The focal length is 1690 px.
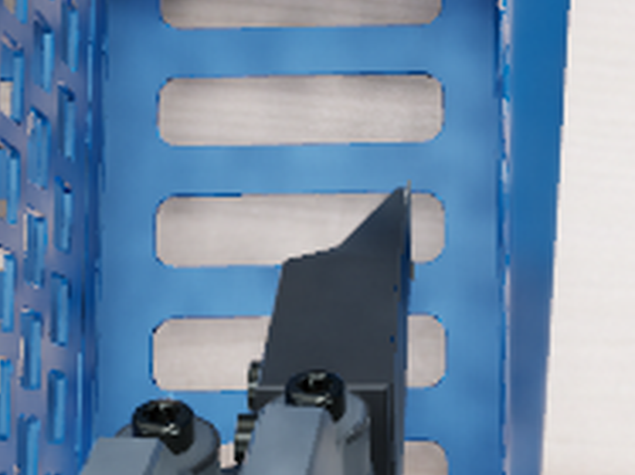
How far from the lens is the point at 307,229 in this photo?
0.339 meters

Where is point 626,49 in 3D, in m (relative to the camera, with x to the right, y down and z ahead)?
(0.062, -0.038, 0.337)

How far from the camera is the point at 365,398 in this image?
0.156m

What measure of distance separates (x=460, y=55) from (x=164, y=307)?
76 millimetres

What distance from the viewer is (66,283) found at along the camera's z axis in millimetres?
317

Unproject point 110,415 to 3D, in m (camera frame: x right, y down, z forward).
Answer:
(-0.039, 0.034, 0.333)

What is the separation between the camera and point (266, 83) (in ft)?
1.128

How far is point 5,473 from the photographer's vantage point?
0.907 ft

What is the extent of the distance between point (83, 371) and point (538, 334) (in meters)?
0.164

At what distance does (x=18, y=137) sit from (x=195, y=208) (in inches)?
2.51

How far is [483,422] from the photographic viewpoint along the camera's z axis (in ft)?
1.067

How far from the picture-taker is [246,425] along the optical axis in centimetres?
16.5

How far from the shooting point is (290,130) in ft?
1.122

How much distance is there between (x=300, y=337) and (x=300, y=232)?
0.572 feet

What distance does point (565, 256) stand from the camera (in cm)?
33.3

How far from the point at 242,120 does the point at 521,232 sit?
0.628ft

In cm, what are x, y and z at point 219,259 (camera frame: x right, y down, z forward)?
(-1.9, 0.4, 34.0)
